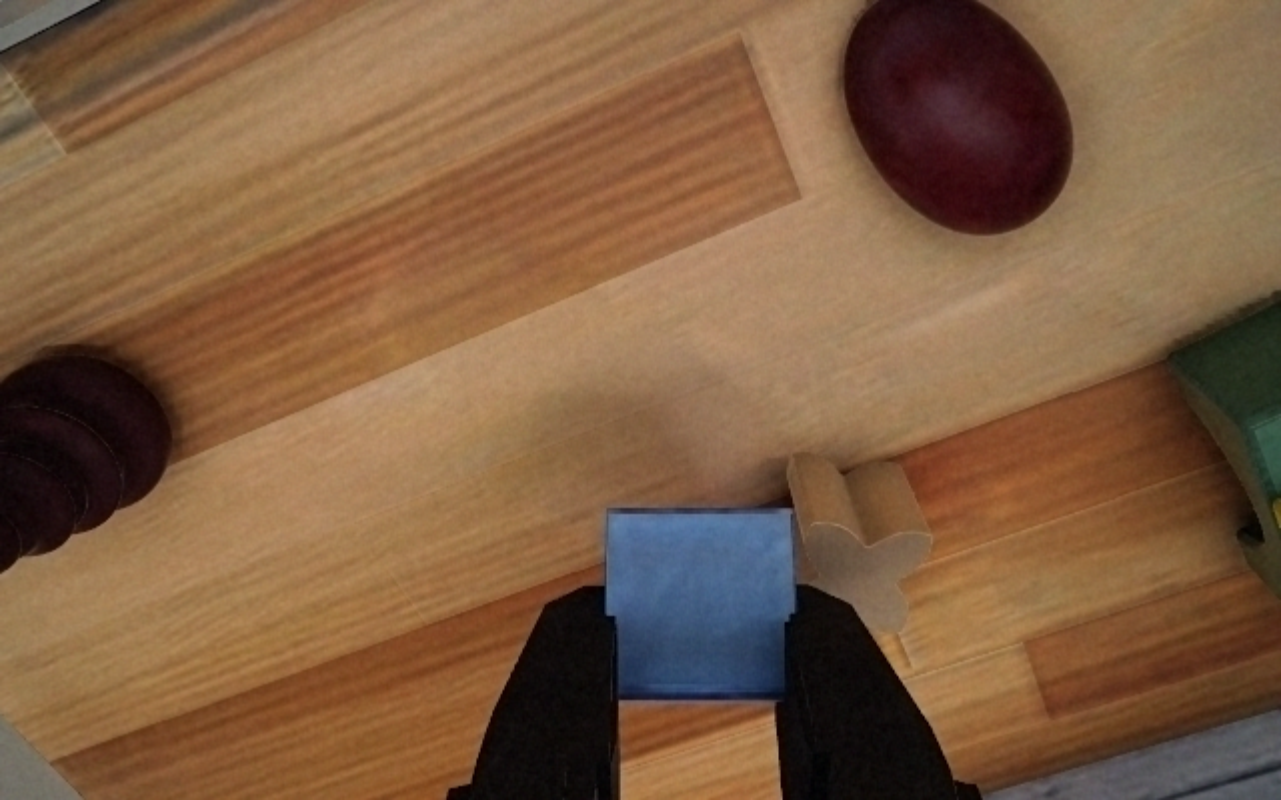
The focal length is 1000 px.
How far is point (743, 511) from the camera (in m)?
0.153
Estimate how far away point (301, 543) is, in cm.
21.8
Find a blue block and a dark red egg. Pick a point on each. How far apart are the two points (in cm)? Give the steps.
Blue block: at (711, 581), depth ≈ 15.0 cm
Dark red egg: at (943, 69), depth ≈ 16.0 cm
Offset across the image ≈ 8.9 cm
Depth offset = 16.0 - 15.0 = 1.0 cm
Straight-line distance = √(offset across the image² + depth offset²) = √(8.9² + 1.0²) = 9.0 cm
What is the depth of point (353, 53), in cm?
17.0
